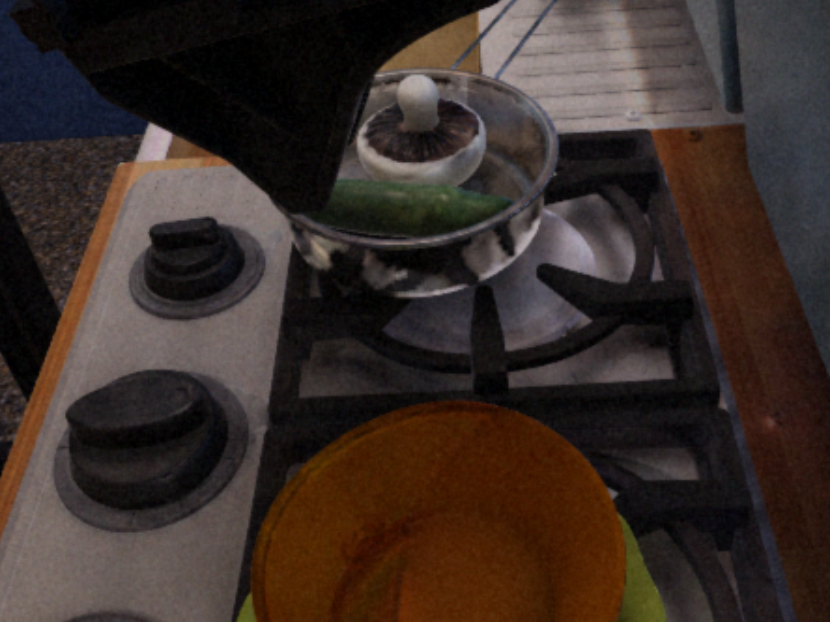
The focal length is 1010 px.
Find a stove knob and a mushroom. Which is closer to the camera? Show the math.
Stove knob: pixel (167, 434), depth ≈ 29.4 cm
Mushroom: pixel (399, 144), depth ≈ 34.1 cm
Depths: 29.4 < 34.1
Closer to the camera: stove knob
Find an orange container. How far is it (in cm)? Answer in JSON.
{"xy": [492, 619], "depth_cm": 23.1}
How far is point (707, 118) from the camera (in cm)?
43.5
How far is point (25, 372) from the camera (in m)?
0.715
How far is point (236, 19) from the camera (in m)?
0.191
